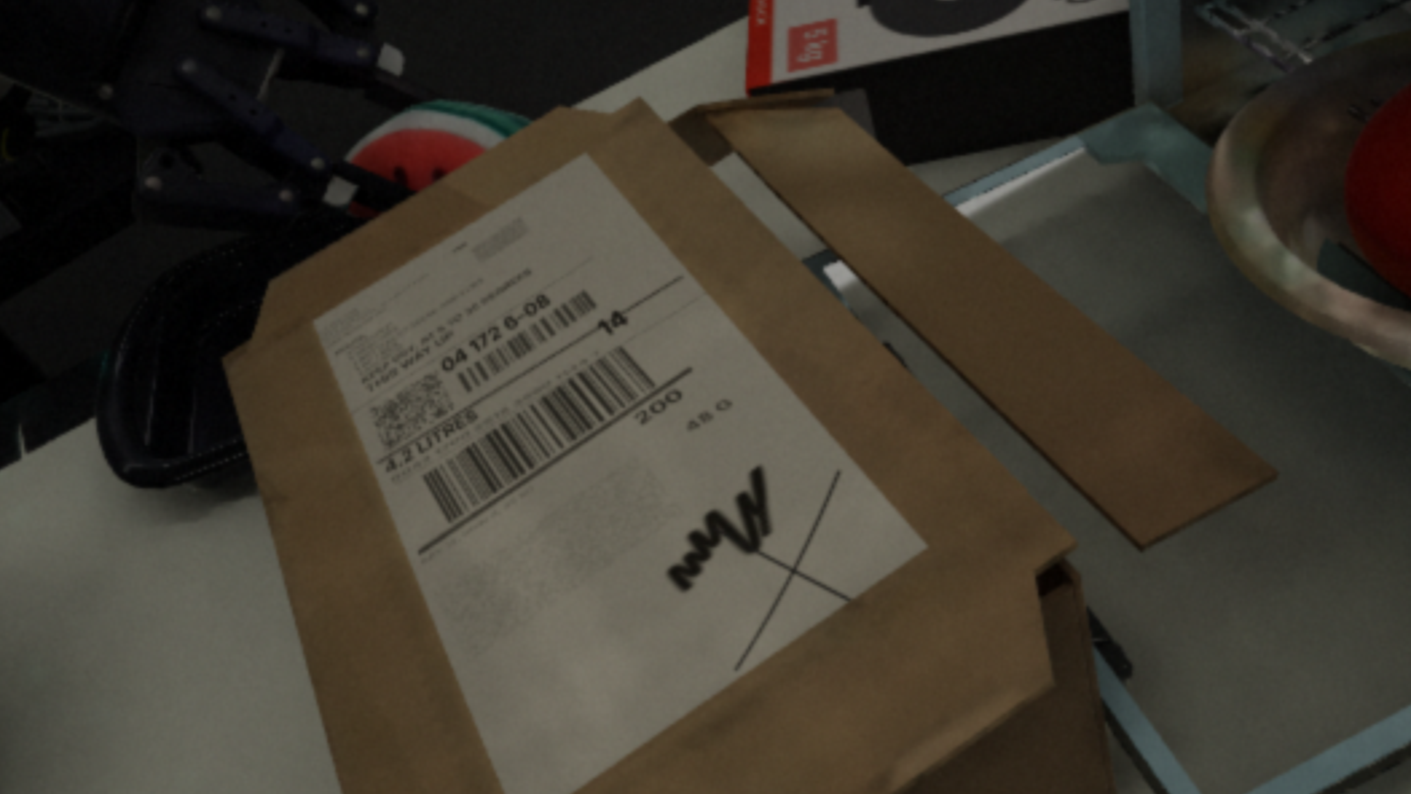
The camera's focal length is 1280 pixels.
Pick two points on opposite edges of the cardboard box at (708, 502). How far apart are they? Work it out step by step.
True size: about 25.2 cm
Edge pixels: (262, 502), (1233, 502)
Size in pixels = 1233 - 262 = 971 px
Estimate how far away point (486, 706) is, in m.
0.283
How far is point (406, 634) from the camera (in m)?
0.305
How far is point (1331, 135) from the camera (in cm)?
40.7
